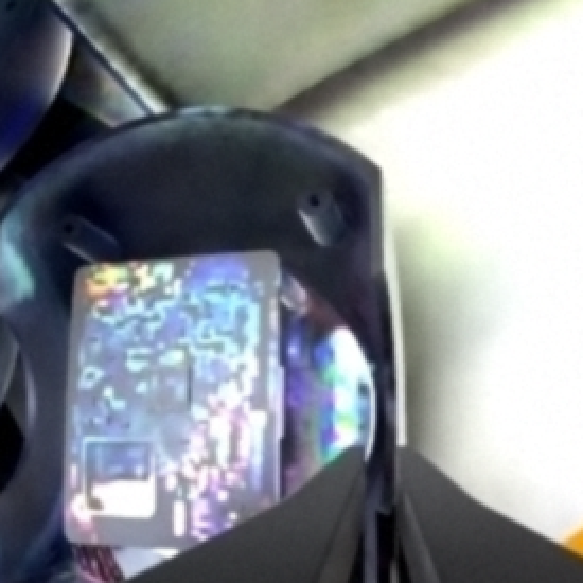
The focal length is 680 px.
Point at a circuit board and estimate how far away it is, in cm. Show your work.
Pixel: (140, 442)
Edge pixels: (173, 256), (173, 551)
Span in the image = 551 - 256 = 295 px
Actual span ≈ 5.1 cm
Distance = focal length · actual span / span in the image = 680 · 5.1 / 295 = 11.8 cm
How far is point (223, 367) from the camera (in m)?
0.113
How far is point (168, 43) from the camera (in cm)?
11.5
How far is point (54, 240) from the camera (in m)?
0.128
